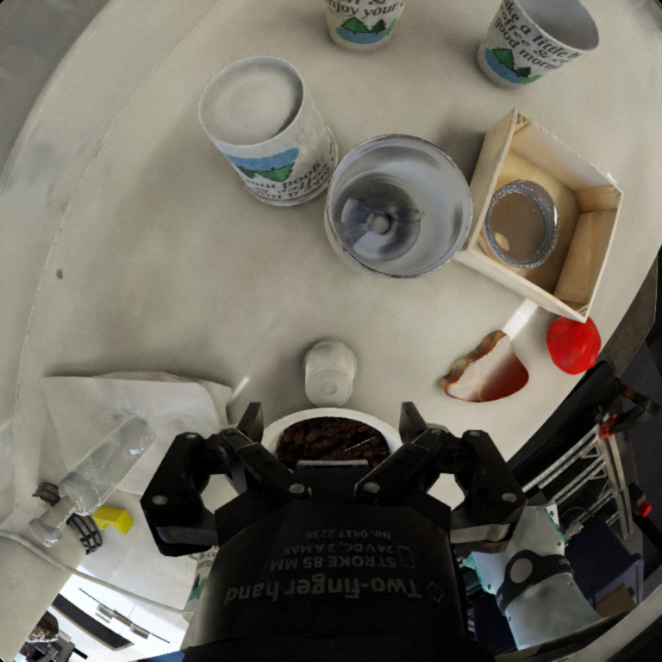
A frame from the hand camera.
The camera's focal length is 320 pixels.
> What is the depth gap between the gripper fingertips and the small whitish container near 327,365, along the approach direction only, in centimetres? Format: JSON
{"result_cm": 5.0}
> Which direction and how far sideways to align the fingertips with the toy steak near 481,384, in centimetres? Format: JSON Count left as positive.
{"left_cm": -14.4}
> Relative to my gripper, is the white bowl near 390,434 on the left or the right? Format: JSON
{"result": "right"}
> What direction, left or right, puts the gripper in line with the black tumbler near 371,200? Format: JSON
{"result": "right"}
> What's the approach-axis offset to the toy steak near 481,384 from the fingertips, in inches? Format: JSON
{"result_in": 3.1}
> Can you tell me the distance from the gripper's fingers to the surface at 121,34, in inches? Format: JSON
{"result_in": 15.2}
